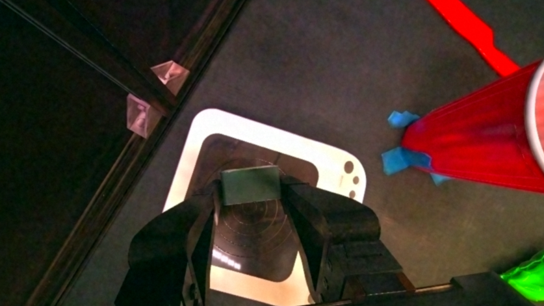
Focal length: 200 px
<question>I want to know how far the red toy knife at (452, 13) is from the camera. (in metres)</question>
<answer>0.270 metres, roughly.</answer>
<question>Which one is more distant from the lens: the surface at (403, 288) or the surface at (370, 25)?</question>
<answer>The surface at (370, 25) is deeper.</answer>
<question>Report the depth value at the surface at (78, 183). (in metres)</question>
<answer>The camera is 0.150 metres from the surface at (78, 183).</answer>
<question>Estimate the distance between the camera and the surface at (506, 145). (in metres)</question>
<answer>0.147 metres from the camera.</answer>
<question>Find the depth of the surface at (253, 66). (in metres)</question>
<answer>0.225 metres or so.</answer>
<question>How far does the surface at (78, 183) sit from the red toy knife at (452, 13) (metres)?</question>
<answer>About 0.434 metres.</answer>
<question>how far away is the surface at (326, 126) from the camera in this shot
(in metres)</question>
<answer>It's roughly 0.234 metres from the lens.</answer>
